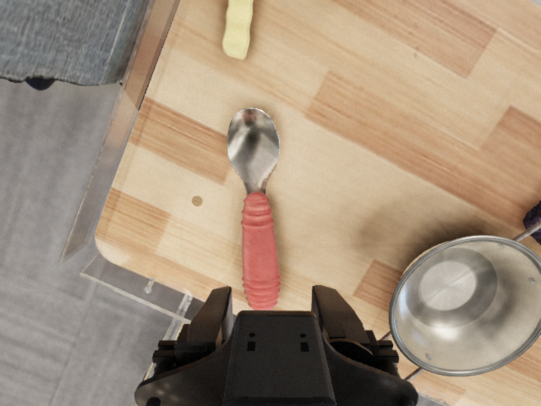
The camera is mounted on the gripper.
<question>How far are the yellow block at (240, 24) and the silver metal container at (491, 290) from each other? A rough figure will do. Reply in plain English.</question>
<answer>Straight-line distance, the yellow block at (240, 24) to the silver metal container at (491, 290): 9 inches.</answer>
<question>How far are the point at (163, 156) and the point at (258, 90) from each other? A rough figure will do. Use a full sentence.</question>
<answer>From the point at (163, 156) to the point at (258, 90) it is 3 inches.</answer>
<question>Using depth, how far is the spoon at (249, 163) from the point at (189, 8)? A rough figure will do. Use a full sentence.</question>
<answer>From the spoon at (249, 163) to the point at (189, 8) it is 4 inches.</answer>
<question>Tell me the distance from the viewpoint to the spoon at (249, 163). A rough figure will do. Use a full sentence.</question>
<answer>Judging by eye, the spoon at (249, 163) is 9 inches from the camera.</answer>
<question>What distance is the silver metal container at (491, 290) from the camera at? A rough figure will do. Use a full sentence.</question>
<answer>Along the camera's viewing axis, the silver metal container at (491, 290) is 10 inches out.</answer>
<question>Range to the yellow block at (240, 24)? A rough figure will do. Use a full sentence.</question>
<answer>The estimated depth of the yellow block at (240, 24) from the camera is 8 inches.</answer>
